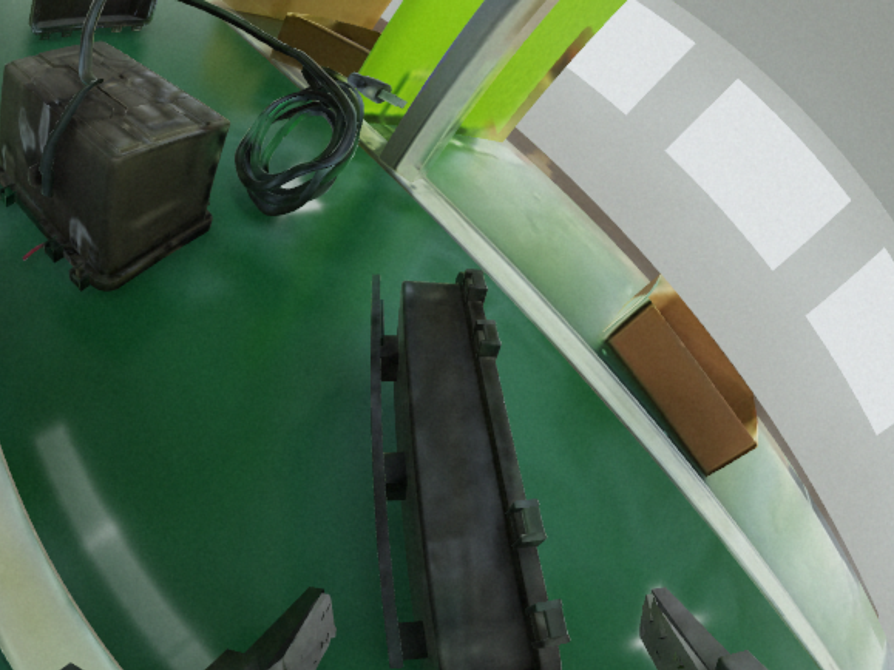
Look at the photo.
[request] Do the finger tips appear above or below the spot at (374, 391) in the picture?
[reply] below
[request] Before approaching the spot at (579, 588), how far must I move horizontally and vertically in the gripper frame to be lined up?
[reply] right 5.9 centimetres, down 7.6 centimetres
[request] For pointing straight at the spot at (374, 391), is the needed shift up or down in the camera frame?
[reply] up
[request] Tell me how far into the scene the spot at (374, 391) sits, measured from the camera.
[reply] 15.5 centimetres
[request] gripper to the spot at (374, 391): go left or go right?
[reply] left
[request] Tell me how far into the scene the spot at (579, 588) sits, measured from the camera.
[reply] 25.3 centimetres
